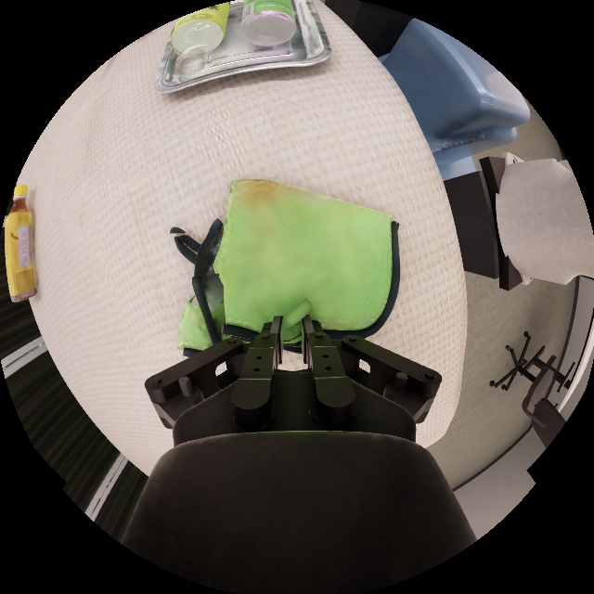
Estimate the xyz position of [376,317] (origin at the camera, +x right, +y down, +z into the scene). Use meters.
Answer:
(0.066, 0.017, 0.165)

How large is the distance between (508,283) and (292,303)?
277mm

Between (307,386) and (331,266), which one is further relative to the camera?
(331,266)

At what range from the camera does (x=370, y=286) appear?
153 mm

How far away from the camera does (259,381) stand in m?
0.07

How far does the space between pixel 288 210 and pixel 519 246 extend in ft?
0.86

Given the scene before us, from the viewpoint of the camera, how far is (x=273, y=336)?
0.382 ft

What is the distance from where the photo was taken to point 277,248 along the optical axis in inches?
5.58

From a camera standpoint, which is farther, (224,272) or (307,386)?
(224,272)

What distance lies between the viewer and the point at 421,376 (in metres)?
0.07

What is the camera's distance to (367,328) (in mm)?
165

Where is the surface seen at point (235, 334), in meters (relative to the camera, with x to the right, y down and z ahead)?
(-0.047, 0.029, 0.152)

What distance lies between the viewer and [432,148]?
0.858 ft

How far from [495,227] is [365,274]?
0.692ft

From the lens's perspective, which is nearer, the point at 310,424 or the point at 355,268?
the point at 310,424

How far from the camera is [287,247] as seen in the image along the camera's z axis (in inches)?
5.58

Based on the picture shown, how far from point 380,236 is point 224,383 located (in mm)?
152

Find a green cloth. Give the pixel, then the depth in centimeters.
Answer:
(354, 292), 15.1 centimeters
